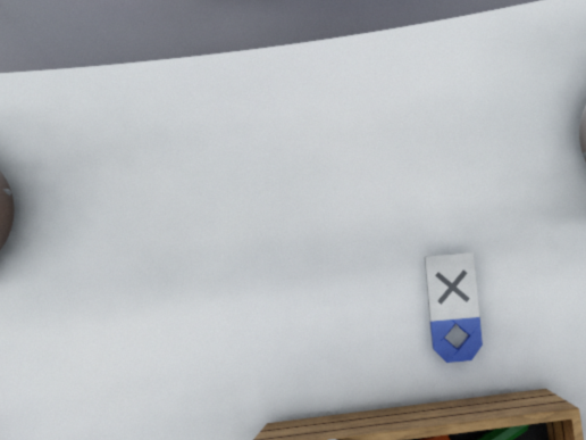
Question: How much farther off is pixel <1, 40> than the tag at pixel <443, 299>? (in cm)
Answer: 63.9cm.

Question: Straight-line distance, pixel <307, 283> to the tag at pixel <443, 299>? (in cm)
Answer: 6.7cm.

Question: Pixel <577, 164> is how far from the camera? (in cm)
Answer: 20.0cm.

